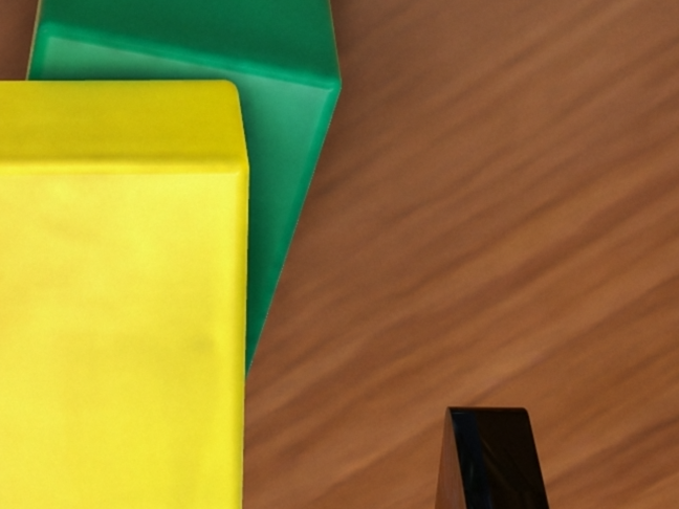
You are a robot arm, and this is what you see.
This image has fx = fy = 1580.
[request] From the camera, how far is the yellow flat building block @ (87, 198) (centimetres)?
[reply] approx. 13.5 cm
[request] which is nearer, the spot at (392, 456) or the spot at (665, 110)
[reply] the spot at (665, 110)
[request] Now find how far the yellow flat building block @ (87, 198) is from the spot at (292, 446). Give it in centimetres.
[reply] approx. 9.1 cm
